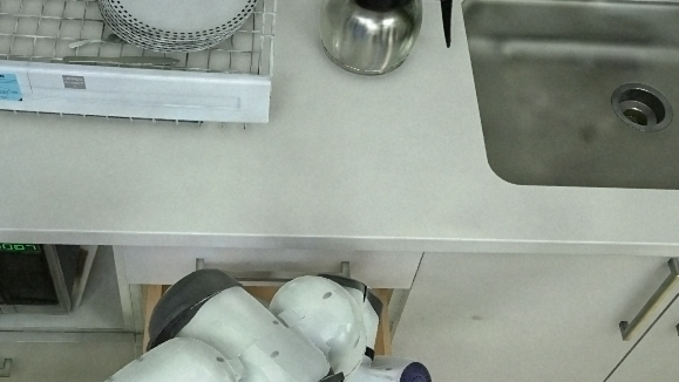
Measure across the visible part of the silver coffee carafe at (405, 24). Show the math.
Actual size ≈ 21.4 cm
Endpoints: (320, 8), (451, 33)
Size in the image = sqrt((451 - 320)^2 + (33 - 8)^2) = 133 px
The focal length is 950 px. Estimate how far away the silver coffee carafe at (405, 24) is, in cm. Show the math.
Depth = focal length * actual size / size in the image = 950 * 21.4 / 133 = 152.9 cm
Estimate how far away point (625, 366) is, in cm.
181.8
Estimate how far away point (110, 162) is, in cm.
140.9
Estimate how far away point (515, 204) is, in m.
1.425
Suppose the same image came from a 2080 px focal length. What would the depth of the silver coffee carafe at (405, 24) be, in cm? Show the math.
Depth = focal length * actual size / size in the image = 2080 * 21.4 / 133 = 334.7 cm
